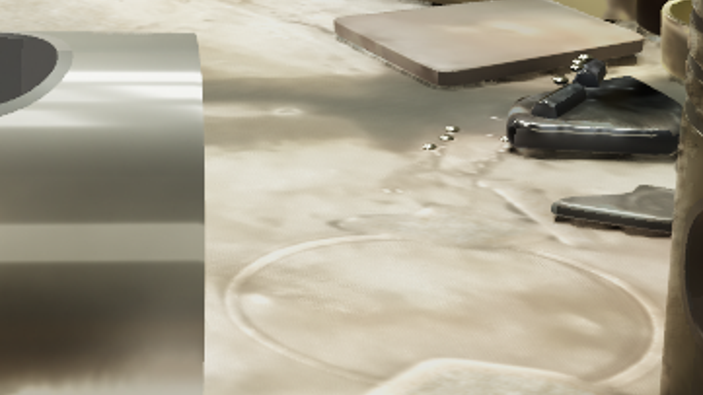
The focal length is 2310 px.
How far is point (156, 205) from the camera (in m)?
0.45
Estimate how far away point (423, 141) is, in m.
0.79
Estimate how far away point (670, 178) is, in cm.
76.1
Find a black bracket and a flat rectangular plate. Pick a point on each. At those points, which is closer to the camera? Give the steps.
Black bracket: pixel (585, 100), depth ~ 80.3 cm
Flat rectangular plate: pixel (505, 39), depth ~ 88.6 cm
Depths: 80.3 < 88.6
Answer: black bracket
